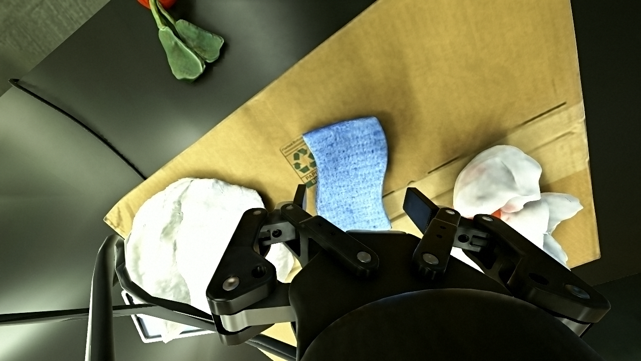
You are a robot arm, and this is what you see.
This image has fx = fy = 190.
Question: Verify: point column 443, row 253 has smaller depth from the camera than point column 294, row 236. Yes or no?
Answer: Yes.

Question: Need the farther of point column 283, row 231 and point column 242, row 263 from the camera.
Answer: Point column 283, row 231.

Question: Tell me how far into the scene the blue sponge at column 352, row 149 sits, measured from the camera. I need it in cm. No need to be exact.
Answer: Approx. 16 centimeters.

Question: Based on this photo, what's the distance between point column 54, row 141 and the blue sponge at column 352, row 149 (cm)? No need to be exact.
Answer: Approx. 72 centimeters.

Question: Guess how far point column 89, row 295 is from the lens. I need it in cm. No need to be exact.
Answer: Approx. 64 centimeters.

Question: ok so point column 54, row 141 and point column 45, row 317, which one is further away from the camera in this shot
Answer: Point column 54, row 141.

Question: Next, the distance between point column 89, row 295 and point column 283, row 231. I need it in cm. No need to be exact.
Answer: Approx. 100 centimeters.

